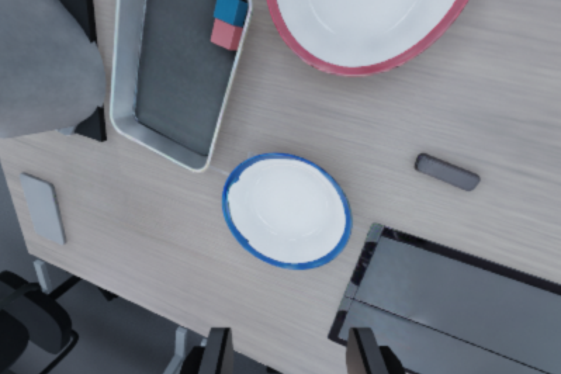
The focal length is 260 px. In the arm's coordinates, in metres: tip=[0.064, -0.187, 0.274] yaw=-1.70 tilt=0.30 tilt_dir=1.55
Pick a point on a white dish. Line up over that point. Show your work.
White dish: pixel (283, 190)
Going straight down, the gripper lands at: (338, 156)
Gap right in the picture ≈ -0.058 m
Gap up in the picture ≈ -0.048 m
Picture right, in the arm's axes = (cos(yaw), sin(yaw)) = (cos(-1.70), sin(-1.70)) = (-0.129, -0.992)
Picture up, in the arm's axes = (-sin(yaw), cos(yaw)) = (0.992, -0.129)
Move = gap right × picture right + gap up × picture up = -0.058 × (-0.129, -0.992) + (-0.048) × (0.992, -0.129) = (-0.040, 0.064) m
Target = tip + move = (0.064, -0.187) + (-0.040, 0.064) = (0.024, -0.123) m
Distance to move = √((-0.040)² + 0.064²) = 0.075 m
Lined up to begin with (within 0.02 m)? 0.075 ≥ 0.02, so no
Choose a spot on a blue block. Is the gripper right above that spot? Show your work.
Blue block: pixel (225, 6)
Going straight down, the gripper lands at: (338, 156)
Gap right in the picture ≈ -0.106 m
Gap up in the picture ≈ 0.135 m
Picture right, in the arm's axes = (cos(yaw), sin(yaw)) = (cos(-1.70), sin(-1.70)) = (-0.129, -0.992)
Picture up, in the arm's axes = (-sin(yaw), cos(yaw)) = (0.992, -0.129)
Move = gap right × picture right + gap up × picture up = -0.106 × (-0.129, -0.992) + 0.135 × (0.992, -0.129) = (0.148, 0.088) m
Target = tip + move = (0.064, -0.187) + (0.148, 0.088) = (0.212, -0.099) m
Distance to move = √(0.148² + 0.088²) = 0.172 m
Lined up (within 0.02 m)? 0.172 ≥ 0.02, so no
